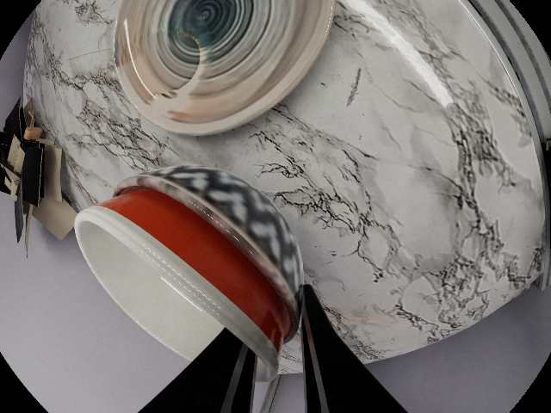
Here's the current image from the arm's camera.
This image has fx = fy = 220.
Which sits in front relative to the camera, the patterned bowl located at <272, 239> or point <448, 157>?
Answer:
the patterned bowl located at <272, 239>
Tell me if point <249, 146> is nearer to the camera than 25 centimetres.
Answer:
yes
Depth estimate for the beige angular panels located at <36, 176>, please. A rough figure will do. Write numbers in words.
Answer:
twenty-one centimetres
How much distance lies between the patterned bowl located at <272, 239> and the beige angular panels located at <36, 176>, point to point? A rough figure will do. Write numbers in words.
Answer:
forty-six centimetres
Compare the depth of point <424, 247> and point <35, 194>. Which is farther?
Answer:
point <35, 194>
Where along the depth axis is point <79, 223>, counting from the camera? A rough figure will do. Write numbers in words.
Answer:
six centimetres
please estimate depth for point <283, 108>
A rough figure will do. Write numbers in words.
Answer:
fifteen centimetres
